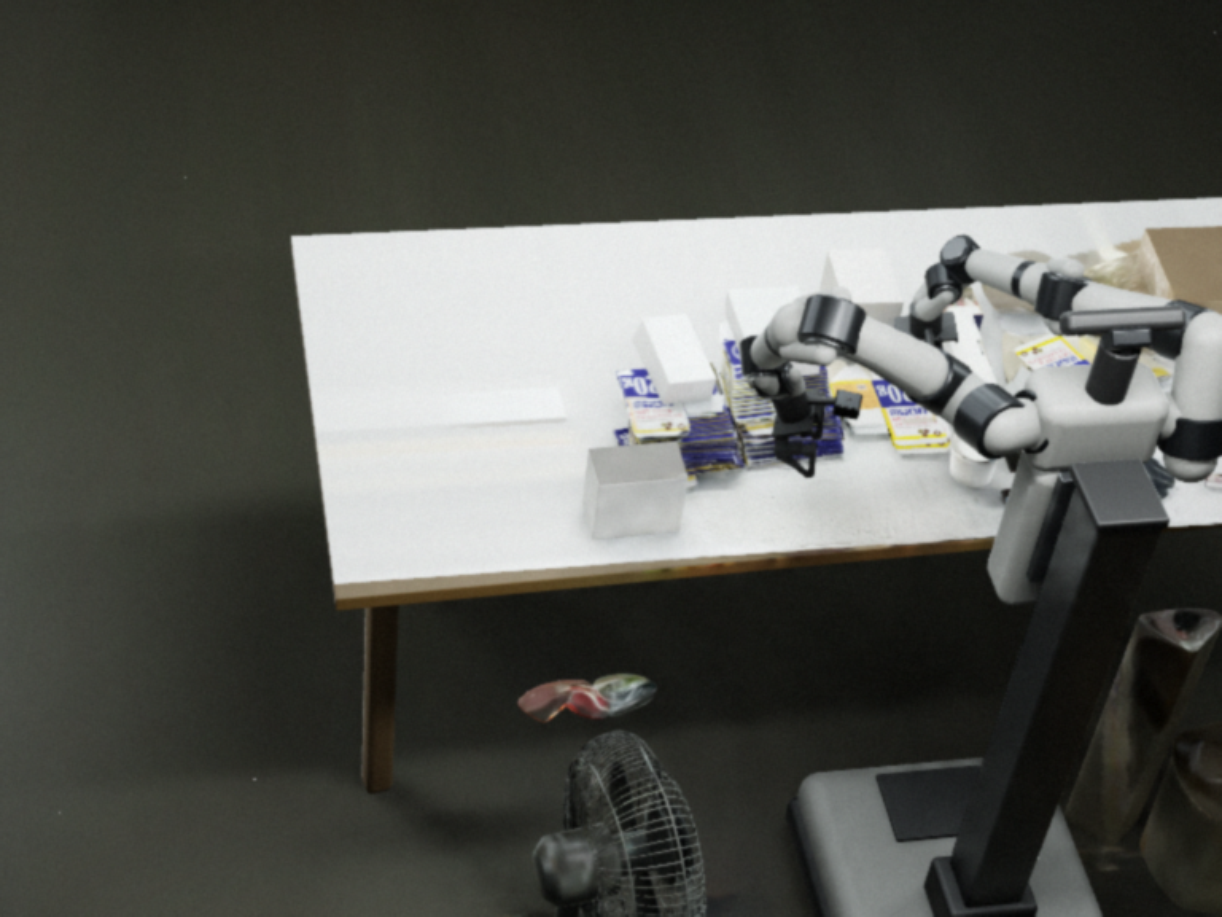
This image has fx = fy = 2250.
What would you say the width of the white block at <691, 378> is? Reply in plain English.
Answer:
A grasp on the white block at <691, 378> requires a jaw opening of about 0.10 m.
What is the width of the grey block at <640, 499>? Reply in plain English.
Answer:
The width of the grey block at <640, 499> is 0.18 m.
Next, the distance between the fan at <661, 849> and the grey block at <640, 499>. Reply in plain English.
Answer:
The estimated distance from the grey block at <640, 499> to the fan at <661, 849> is 0.57 m.
